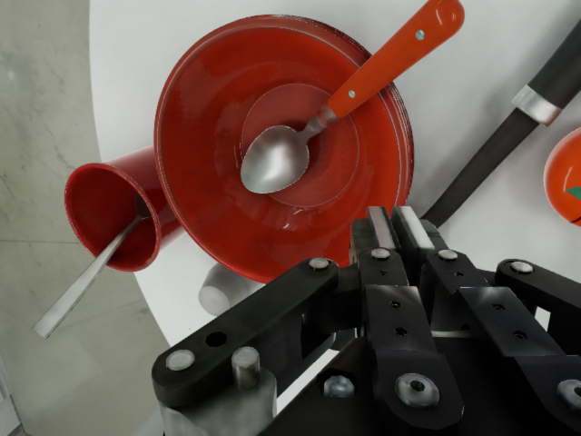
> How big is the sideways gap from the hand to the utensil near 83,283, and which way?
Left: 20.0 cm
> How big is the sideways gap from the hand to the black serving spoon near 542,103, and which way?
Right: 9.2 cm
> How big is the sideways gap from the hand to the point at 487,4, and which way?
Right: 7.0 cm
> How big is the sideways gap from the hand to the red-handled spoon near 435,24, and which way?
Right: 1.7 cm
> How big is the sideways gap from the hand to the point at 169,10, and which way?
Left: 13.6 cm
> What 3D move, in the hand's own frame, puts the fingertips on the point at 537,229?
Right: 12.1 cm, down: 4.9 cm, forward: 10.5 cm
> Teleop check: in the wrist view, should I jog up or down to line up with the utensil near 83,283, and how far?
Down: 10.6 cm
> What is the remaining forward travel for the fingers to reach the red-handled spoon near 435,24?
About 3.2 cm
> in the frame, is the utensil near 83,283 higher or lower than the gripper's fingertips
Lower
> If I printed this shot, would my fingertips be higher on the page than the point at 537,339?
Yes
